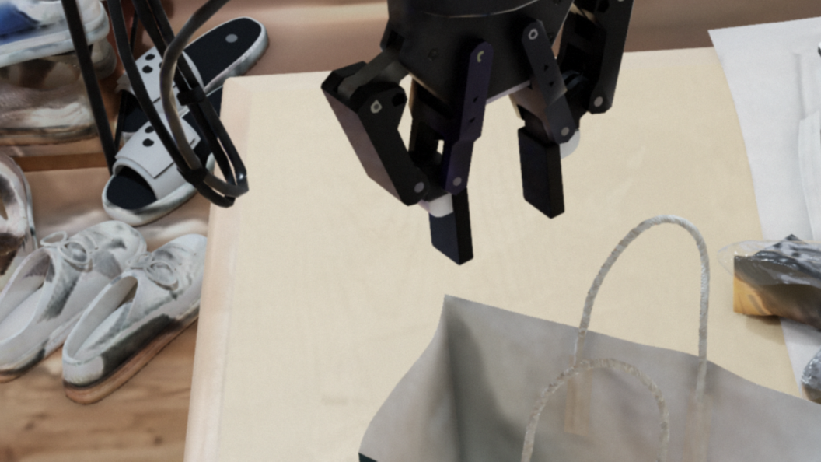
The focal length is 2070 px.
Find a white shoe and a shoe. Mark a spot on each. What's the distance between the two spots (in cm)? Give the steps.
White shoe: at (154, 320), depth ≈ 238.1 cm
Shoe: at (11, 15), depth ≈ 242.4 cm
Difference in the image plane ≈ 39.3 cm
Depth difference = 242.4 − 238.1 = 4.3 cm
Total distance = √(difference in the image plane² + depth difference²) = √(39.3² + 4.3²) = 39.5 cm
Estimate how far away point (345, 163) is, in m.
1.49
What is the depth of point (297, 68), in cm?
272.2
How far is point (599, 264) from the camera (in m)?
1.40
